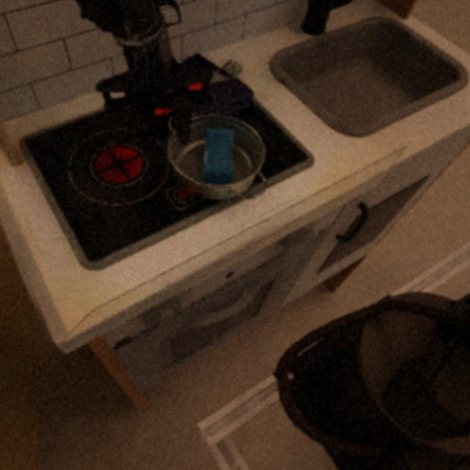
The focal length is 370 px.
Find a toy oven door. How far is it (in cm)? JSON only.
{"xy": [220, 324], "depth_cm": 61.7}
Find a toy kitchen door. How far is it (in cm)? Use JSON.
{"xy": [346, 239], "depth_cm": 56.3}
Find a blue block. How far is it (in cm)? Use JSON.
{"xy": [224, 142], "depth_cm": 39.4}
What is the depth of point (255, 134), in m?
0.395
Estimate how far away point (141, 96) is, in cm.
32.0
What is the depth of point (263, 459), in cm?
87.9
